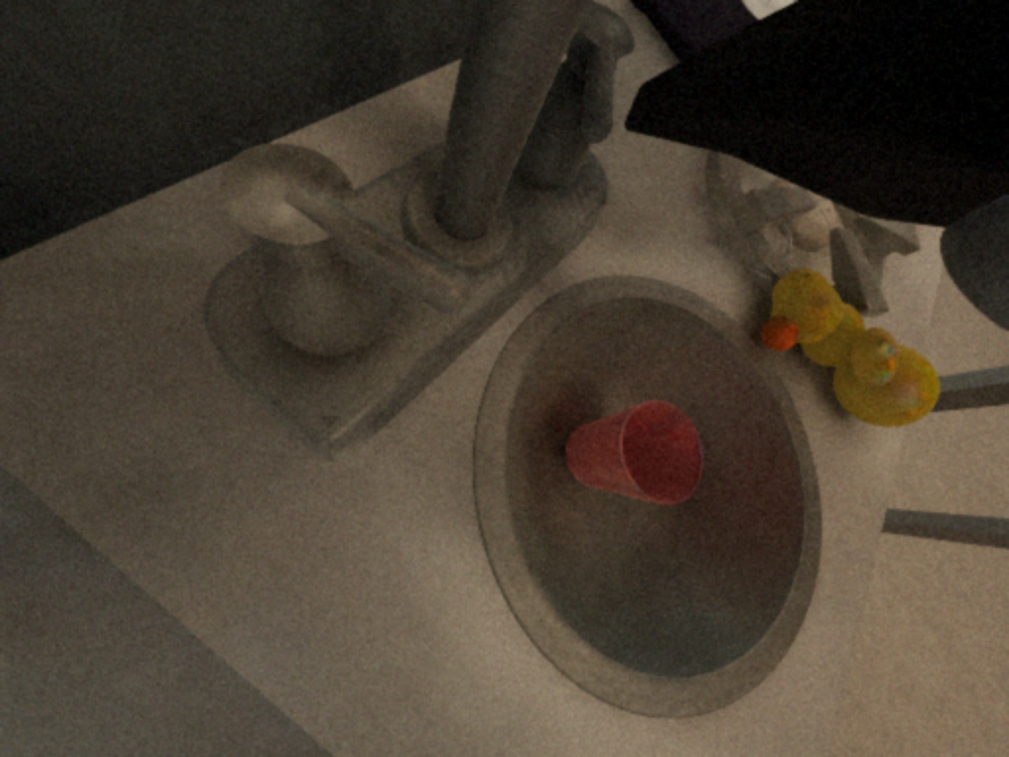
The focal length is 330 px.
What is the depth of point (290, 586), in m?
0.09
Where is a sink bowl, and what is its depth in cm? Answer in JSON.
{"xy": [696, 582], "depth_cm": 15.4}
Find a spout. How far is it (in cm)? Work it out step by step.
Pixel: (481, 129)
Opposite edges: (455, 90), (533, 124)
Apparent span = √((533 - 455)² + (124 - 90)²) = 85 px
Physical span ≈ 1.8 cm
Depth = focal length · physical span / apparent span = 330 · 1.8 / 85 = 7.0 cm
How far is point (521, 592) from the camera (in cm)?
10.3
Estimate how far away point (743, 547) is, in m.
0.16
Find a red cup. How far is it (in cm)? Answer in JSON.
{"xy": [672, 452], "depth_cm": 15.6}
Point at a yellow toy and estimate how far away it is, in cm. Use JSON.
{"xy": [866, 381], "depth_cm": 15.2}
